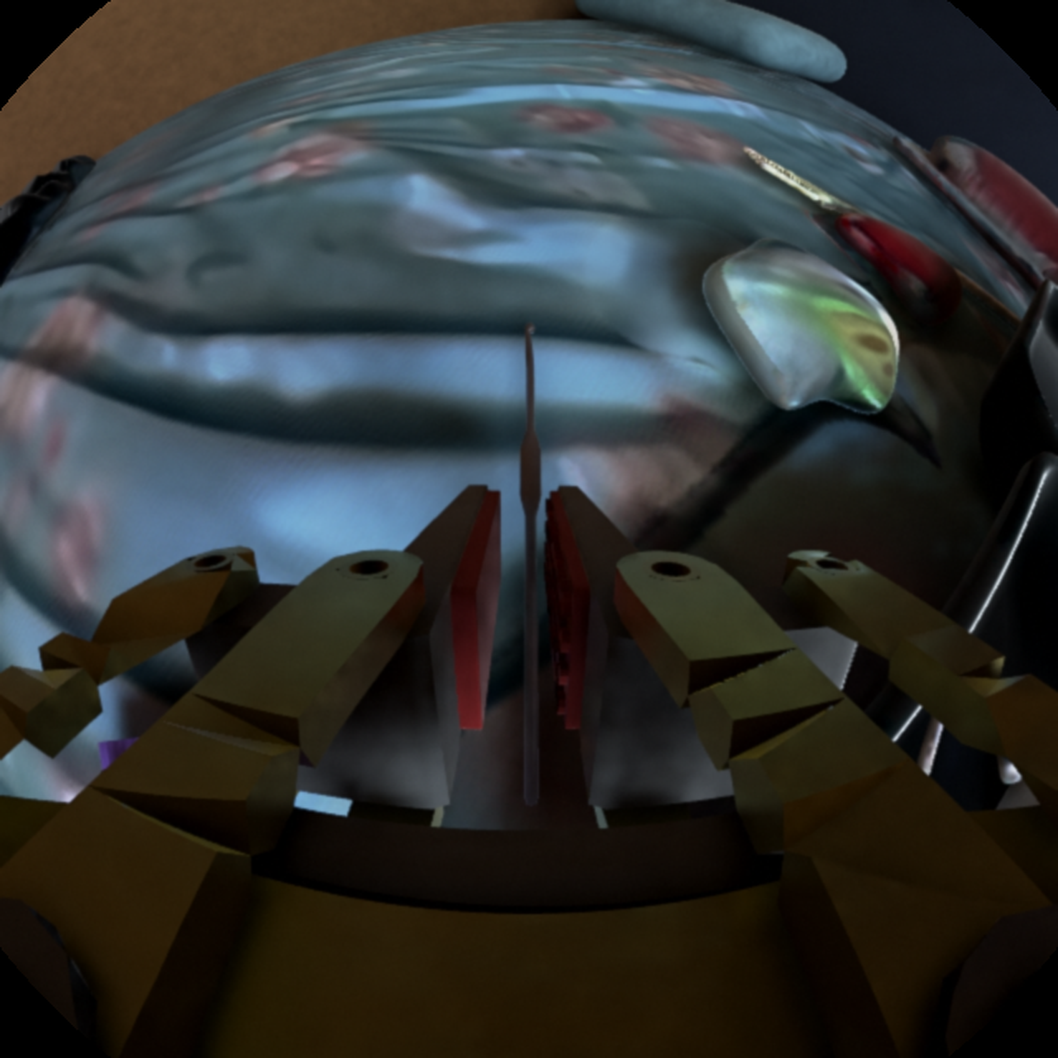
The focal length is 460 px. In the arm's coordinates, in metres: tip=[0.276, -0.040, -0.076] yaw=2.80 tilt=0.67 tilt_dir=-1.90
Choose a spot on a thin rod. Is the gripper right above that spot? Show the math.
Thin rod: at (529, 488)
Spot straight below the gripper: (522, 552)
Gap right in the picture ≈ 0.002 m
Gap up in the picture ≈ 0.016 m
Picture right, in the arm's axes = (cos(yaw), sin(yaw)) = (cos(2.80), sin(2.80)) = (-0.942, 0.335)
Picture up, in the arm's axes = (-sin(yaw), cos(yaw)) = (-0.335, -0.942)
Move = gap right × picture right + gap up × picture up = 0.002 × (-0.942, 0.335) + 0.016 × (-0.335, -0.942) = (-0.007, -0.014) m
Goal = tip + move = (0.276, -0.040) + (-0.007, -0.014) = (0.269, -0.054) m
Distance to move = √((-0.007)² + (-0.014)²) = 0.016 m
Lined up (within 0.02 m)? 0.016 < 0.02, so yes
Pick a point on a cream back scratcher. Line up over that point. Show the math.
Cream back scratcher: at (819, 197)
Spot straight below the gripper: (522, 552)
Gap right in the picture ≈ 0.177 m
Gap up in the picture ≈ 0.224 m
Picture right, in the arm's axes = (cos(yaw), sin(yaw)) = (cos(2.80), sin(2.80)) = (-0.942, 0.335)
Picture up, in the arm's axes = (-sin(yaw), cos(yaw)) = (-0.335, -0.942)
Move = gap right × picture right + gap up × picture up = 0.177 × (-0.942, 0.335) + 0.224 × (-0.335, -0.942) = (-0.242, -0.152) m
Goal = tip + move = (0.276, -0.040) + (-0.242, -0.152) = (0.034, -0.192) m
Distance to move = √((-0.242)² + (-0.152)²) = 0.286 m
Lined up before moving (within 0.02 m)? 0.286 ≥ 0.02, so no
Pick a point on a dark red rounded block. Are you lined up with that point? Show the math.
Dark red rounded block: at (919, 281)
Spot straight below the gripper: (522, 552)
Gap right in the picture ≈ 0.200 m
Gap up in the picture ≈ 0.138 m
Picture right, in the arm's axes = (cos(yaw), sin(yaw)) = (cos(2.80), sin(2.80)) = (-0.942, 0.335)
Picture up, in the arm's axes = (-sin(yaw), cos(yaw)) = (-0.335, -0.942)
Move = gap right × picture right + gap up × picture up = 0.200 × (-0.942, 0.335) + 0.138 × (-0.335, -0.942) = (-0.235, -0.063) m
Goal = tip + move = (0.276, -0.040) + (-0.235, -0.063) = (0.041, -0.103) m
Distance to move = √((-0.235)² + (-0.063)²) = 0.243 m
Lined up (within 0.02 m)? 0.243 ≥ 0.02, so no
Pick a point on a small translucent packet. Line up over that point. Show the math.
Small translucent packet: at (824, 323)
Spot straight below the gripper: (522, 552)
Gap right in the picture ≈ 0.098 m
Gap up in the picture ≈ 0.071 m
Picture right, in the arm's axes = (cos(yaw), sin(yaw)) = (cos(2.80), sin(2.80)) = (-0.942, 0.335)
Picture up, in the arm's axes = (-sin(yaw), cos(yaw)) = (-0.335, -0.942)
Move = gap right × picture right + gap up × picture up = 0.098 × (-0.942, 0.335) + 0.071 × (-0.335, -0.942) = (-0.116, -0.034) m
Goal = tip + move = (0.276, -0.040) + (-0.116, -0.034) = (0.160, -0.074) m
Distance to move = √((-0.116)² + (-0.034)²) = 0.121 m
Lined up before moving (within 0.02 m)? 0.121 ≥ 0.02, so no
